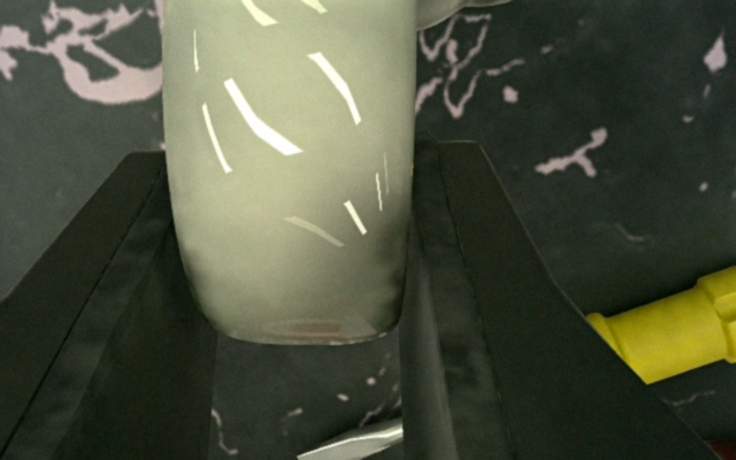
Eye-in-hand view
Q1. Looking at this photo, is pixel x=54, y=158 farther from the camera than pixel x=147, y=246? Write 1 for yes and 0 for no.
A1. 1

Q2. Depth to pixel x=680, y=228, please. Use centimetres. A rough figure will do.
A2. 19 centimeters

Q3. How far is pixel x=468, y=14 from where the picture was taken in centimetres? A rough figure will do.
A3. 18 centimeters

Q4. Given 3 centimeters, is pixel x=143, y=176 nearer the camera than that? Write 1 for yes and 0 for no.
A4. 0

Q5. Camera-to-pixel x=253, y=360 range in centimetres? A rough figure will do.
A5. 20 centimeters

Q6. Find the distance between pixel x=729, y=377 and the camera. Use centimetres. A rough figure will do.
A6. 21 centimeters

